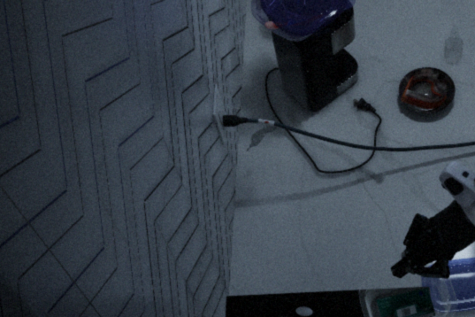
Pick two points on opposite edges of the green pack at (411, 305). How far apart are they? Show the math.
Physical size ≈ 9.3 cm
Edges: (379, 314), (431, 301)
Size in pixels = √((431 - 379)² + (314 - 301)²) = 54 px
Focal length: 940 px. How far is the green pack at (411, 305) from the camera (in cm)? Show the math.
Distance = focal length · physical size / size in pixels = 940 · 9.3 / 54 = 161.9 cm
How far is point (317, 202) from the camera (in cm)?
215.9
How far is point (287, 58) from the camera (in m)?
2.17
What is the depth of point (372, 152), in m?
2.20
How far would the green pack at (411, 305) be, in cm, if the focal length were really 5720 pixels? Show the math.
Distance = focal length · physical size / size in pixels = 5720 · 9.3 / 54 = 985.1 cm
